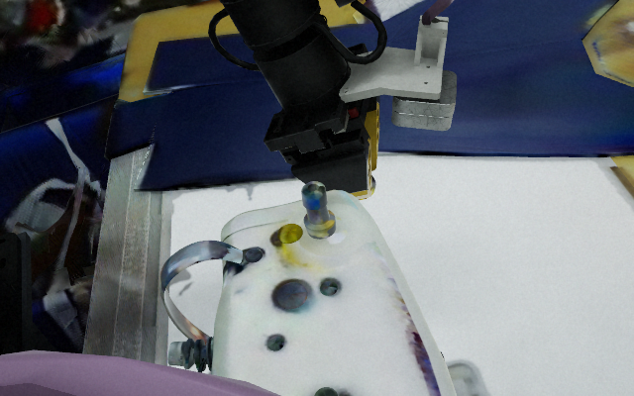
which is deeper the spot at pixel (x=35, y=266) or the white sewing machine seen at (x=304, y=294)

the spot at pixel (x=35, y=266)

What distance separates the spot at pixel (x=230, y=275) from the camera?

roughly 29.5 cm

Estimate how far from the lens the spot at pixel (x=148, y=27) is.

roughly 98.1 cm

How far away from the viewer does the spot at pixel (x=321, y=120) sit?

roughly 40.8 cm

